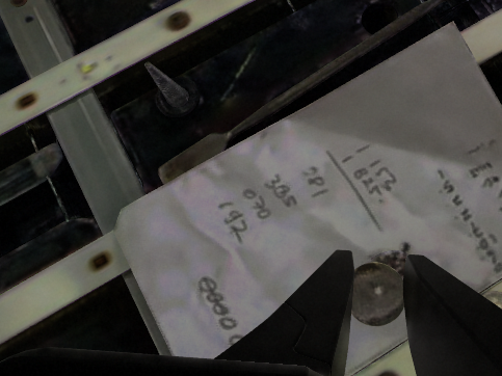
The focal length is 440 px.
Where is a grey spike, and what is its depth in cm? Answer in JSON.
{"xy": [175, 105], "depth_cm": 18.1}
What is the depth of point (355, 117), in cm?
17.1
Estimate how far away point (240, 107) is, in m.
0.18
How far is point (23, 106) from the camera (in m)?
0.18
